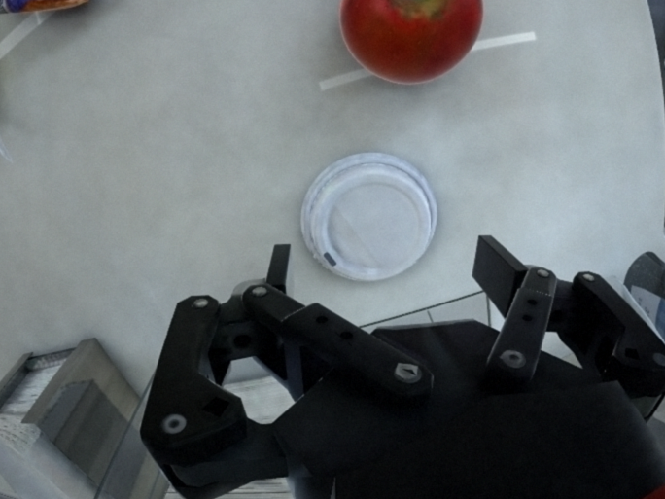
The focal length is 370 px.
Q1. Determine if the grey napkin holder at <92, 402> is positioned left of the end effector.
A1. Yes.

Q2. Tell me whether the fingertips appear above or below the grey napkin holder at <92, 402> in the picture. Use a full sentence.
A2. The fingertips appear above the grey napkin holder at <92, 402> in the picture.

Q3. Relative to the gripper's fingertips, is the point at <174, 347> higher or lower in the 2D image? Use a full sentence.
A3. In the 2D image, the point at <174, 347> appears lower than the gripper's fingertips.

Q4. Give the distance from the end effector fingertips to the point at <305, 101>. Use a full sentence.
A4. The gap between the jaw tips and the point at <305, 101> is about 0.105 metres.

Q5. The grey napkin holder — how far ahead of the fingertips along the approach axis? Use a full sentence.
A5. The approach depth from the fingertips to the grey napkin holder is about 0.031 metres.

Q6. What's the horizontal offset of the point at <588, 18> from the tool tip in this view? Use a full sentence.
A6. To line the gripper up with the point at <588, 18>, it needs to move 0.165 metres right.

